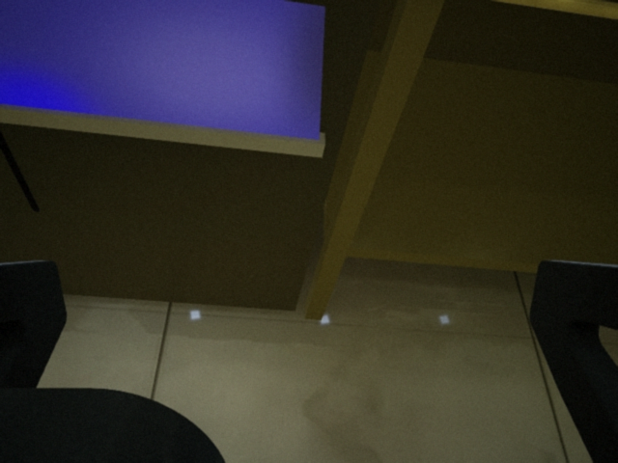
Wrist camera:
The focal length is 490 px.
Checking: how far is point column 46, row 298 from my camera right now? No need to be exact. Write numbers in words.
ten centimetres

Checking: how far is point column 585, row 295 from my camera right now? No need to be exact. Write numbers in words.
eight centimetres

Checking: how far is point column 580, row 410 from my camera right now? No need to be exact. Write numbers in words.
nine centimetres

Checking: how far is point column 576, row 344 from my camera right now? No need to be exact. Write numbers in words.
nine centimetres

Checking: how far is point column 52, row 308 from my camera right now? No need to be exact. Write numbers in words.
ten centimetres

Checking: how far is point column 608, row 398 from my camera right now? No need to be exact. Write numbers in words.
eight centimetres

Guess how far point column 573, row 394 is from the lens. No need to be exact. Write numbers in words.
nine centimetres

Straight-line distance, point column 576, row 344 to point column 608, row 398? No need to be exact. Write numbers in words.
one centimetre

